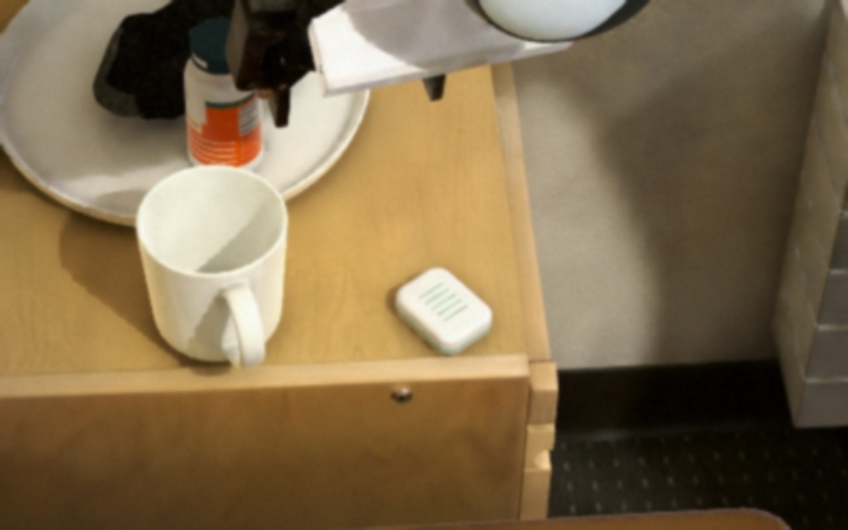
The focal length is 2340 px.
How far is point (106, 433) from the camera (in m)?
1.480
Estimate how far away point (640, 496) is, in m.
2.287
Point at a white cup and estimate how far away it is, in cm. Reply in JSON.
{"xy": [206, 227], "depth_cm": 148.0}
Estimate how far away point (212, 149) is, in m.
1.544
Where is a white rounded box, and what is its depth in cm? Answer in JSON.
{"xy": [448, 303], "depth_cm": 148.4}
